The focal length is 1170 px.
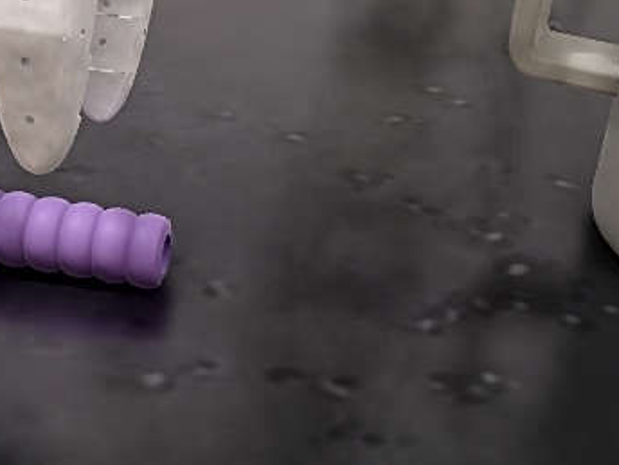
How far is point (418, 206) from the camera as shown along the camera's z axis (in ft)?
0.857

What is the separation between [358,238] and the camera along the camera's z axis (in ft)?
0.809

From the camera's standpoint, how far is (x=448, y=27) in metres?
0.363

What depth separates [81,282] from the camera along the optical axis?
8.82 inches

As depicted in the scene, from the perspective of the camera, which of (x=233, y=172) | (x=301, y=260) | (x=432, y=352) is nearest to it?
(x=432, y=352)

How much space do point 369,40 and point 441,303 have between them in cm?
13.9

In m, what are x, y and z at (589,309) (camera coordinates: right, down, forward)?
(0.055, 0.015, 0.230)

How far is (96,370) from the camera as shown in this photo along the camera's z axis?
0.201 metres

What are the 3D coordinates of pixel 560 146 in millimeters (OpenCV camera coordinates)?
(63, -21, 295)

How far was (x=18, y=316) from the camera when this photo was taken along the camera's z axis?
21.3 cm

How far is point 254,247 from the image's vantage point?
240 millimetres

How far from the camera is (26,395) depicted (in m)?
0.193

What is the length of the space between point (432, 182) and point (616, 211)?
1.79 inches

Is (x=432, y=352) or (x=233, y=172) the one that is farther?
(x=233, y=172)

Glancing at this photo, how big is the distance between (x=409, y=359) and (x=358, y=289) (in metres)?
0.024

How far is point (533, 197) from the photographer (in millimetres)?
270

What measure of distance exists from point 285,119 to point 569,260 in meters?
0.085

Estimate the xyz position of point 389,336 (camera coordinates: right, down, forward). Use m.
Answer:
(0.015, 0.019, 0.216)

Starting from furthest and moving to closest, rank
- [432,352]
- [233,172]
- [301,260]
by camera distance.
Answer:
[233,172]
[301,260]
[432,352]

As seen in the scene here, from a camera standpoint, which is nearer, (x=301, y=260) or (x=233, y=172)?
(x=301, y=260)

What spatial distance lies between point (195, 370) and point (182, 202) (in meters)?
0.060

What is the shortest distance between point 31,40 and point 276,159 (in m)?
0.103
